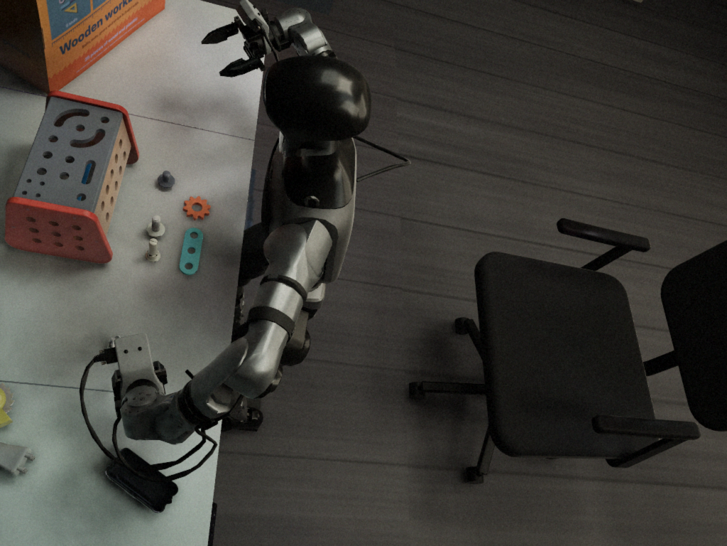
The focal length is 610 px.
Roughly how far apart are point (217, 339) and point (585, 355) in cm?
104.3

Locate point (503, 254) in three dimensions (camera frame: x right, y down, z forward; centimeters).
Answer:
(40.4, -5.2, 175.1)

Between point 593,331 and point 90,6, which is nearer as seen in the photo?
point 90,6

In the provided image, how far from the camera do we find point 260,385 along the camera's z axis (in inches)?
30.39

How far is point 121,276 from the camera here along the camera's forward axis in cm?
113.0

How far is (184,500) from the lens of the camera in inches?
39.01

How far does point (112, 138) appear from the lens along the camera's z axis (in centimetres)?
107.7

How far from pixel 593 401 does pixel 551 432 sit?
17.4 cm

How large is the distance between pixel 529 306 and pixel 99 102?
1185 mm

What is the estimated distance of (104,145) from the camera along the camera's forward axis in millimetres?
1065

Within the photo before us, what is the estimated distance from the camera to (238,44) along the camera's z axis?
1490mm

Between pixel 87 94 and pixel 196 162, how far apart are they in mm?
270

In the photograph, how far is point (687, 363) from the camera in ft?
5.318

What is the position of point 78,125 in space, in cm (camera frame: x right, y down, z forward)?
(-50.2, -25.9, 107.0)

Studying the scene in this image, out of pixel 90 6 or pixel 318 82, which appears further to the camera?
pixel 90 6

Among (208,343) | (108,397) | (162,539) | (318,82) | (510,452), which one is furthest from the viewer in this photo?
(510,452)

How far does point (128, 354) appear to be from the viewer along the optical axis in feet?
2.959

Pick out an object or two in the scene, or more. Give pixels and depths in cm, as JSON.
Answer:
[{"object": "office chair", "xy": [557, 406], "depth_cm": 157.2}, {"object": "toy saw", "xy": [12, 464], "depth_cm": 91.0}, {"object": "toy workbench", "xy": [60, 210], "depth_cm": 97.9}, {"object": "orange gear", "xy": [191, 203], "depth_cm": 123.6}, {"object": "teal strip", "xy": [195, 259], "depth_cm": 118.6}]
